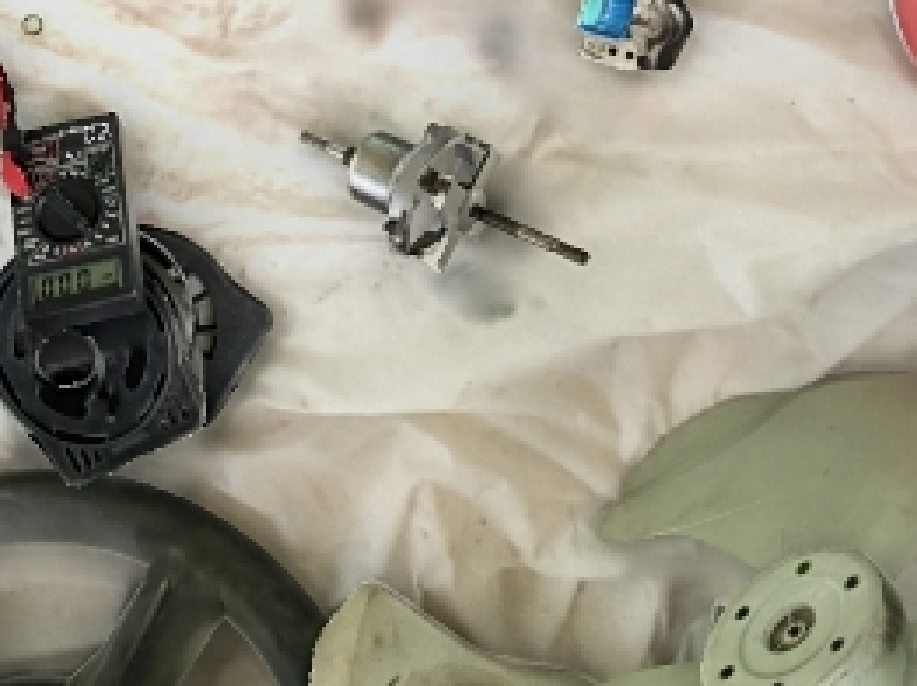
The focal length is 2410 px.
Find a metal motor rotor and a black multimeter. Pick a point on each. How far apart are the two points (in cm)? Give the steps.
Metal motor rotor: at (393, 190), depth ~ 136.4 cm
Black multimeter: at (54, 183), depth ~ 139.1 cm
Offset across the image ~ 19.7 cm
Depth offset = 139.1 - 136.4 = 2.7 cm
Straight-line distance = sqrt(offset across the image**2 + depth offset**2) = sqrt(19.7**2 + 2.7**2) = 19.9 cm
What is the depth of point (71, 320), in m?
1.365
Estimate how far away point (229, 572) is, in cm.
138.5
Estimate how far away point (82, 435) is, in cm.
139.0
